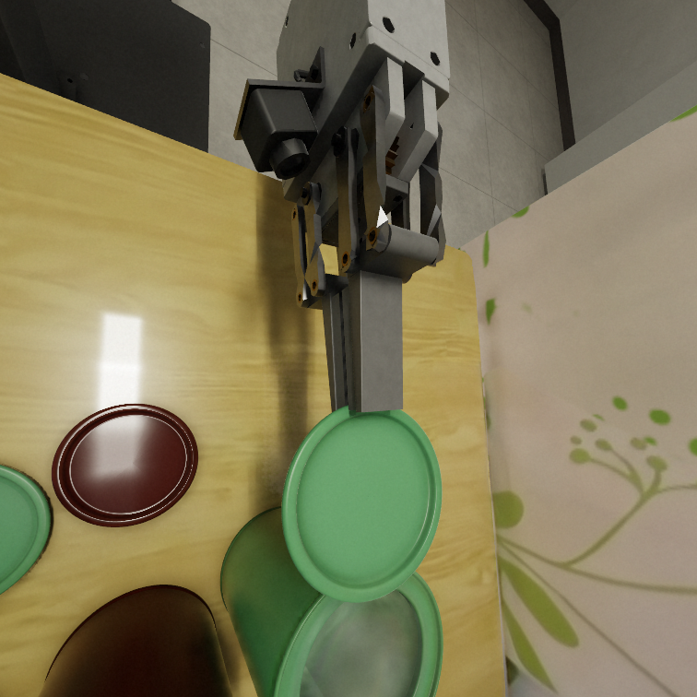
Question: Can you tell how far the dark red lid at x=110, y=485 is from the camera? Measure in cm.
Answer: ~20.2 cm.

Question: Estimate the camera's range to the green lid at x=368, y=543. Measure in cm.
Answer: ~12.8 cm.

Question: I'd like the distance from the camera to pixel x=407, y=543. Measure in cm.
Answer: ~13.9 cm.

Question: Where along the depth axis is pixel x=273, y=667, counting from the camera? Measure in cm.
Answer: ~11.9 cm.

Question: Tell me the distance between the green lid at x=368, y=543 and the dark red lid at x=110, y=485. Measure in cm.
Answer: ~19.4 cm.

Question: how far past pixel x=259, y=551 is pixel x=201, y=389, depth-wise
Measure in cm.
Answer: ~5.8 cm.

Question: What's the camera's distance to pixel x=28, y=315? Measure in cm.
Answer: ~20.8 cm.

